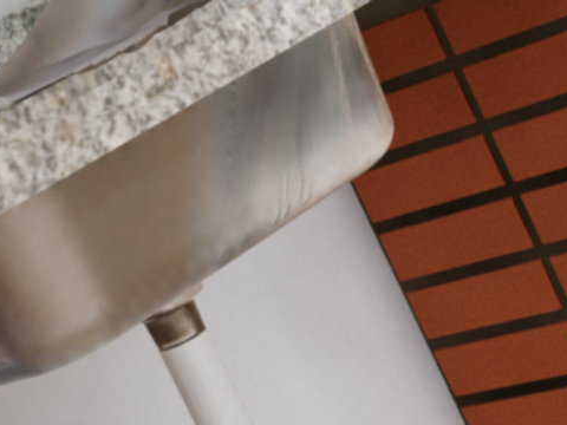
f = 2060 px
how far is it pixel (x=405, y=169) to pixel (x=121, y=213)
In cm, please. 81
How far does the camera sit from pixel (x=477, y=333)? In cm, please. 223
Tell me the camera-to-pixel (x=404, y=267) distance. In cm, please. 225
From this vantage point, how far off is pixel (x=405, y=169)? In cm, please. 219
